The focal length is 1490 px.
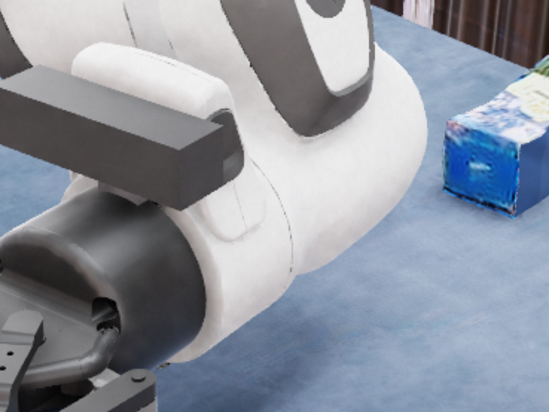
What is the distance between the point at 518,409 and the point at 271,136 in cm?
18.5

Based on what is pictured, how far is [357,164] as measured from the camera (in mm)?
659

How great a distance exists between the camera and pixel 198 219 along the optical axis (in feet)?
1.928

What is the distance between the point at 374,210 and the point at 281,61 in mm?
96

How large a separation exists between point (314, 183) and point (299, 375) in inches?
4.84

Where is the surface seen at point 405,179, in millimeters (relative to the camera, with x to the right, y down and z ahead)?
(61, -13, 698)

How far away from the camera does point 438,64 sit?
3.569ft

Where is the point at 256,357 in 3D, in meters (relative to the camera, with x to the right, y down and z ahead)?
(-0.009, 0.074, 0.738)

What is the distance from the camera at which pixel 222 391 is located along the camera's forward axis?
71.1 centimetres

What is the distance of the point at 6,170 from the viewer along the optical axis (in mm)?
914

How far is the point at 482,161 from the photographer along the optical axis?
87.0 centimetres

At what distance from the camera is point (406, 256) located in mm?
831

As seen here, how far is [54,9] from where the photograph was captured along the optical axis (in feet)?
2.172

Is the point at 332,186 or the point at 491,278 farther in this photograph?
the point at 491,278

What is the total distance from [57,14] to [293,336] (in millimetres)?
203

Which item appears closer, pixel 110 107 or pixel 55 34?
pixel 110 107

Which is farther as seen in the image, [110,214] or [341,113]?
[341,113]

